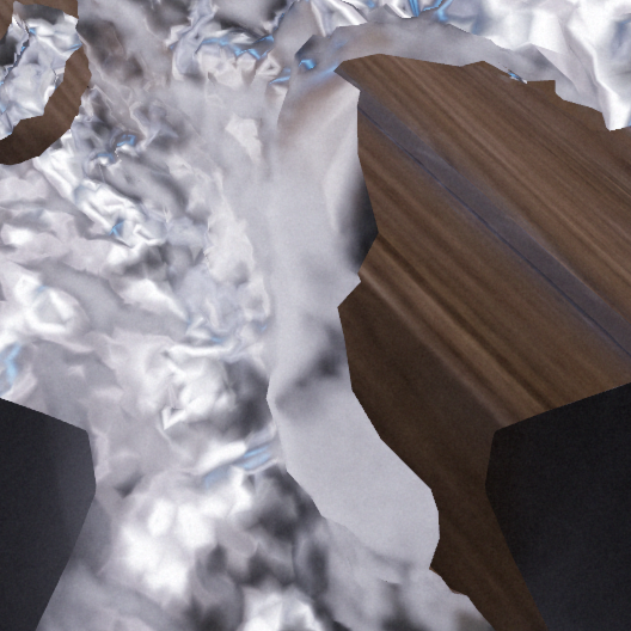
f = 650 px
how far sideways is the surface at (371, 77) from the tool tip
a. 41 millimetres to the right
b. 41 millimetres to the left
Answer: a. 41 millimetres to the right
The surface at (1, 362) is how far from the camera?
a. 120 millimetres
b. 197 millimetres
Answer: a. 120 millimetres
In the wrist camera's image, what's the vertical gap between the surface at (371, 77) and the gripper's pointing direction?
a. 34 millimetres up
b. 34 millimetres down
Answer: a. 34 millimetres up
Checking: how far is the surface at (371, 77) from my camera right now?
a. 318 millimetres
b. 565 millimetres
c. 1003 millimetres
Answer: a. 318 millimetres
lateral/vertical alignment correction for the surface at (1, 362)
a. 54 millimetres to the left, then 5 millimetres up
b. 54 millimetres to the right, then 5 millimetres up
Answer: a. 54 millimetres to the left, then 5 millimetres up
